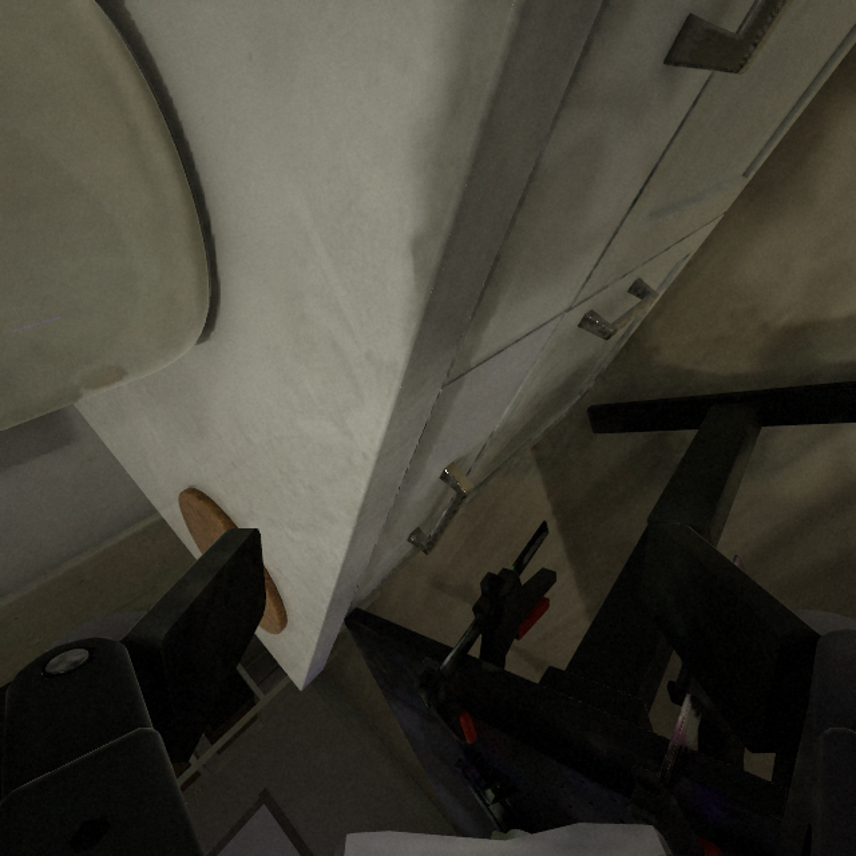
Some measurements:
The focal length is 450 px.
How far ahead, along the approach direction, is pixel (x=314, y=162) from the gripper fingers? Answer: 6.0cm along the approach axis.
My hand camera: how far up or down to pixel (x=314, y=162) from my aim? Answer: That's 10.6cm up, gripper frame.
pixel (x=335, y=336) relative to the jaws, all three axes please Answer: Approximately 4.4cm left, 4.9cm up and 8.4cm forward.
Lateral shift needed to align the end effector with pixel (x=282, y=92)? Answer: About 5.3cm left, I think.
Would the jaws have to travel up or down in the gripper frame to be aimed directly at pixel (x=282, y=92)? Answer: It's up in the gripper's frame.
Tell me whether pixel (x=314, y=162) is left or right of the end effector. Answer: For pixel (x=314, y=162), it's left.
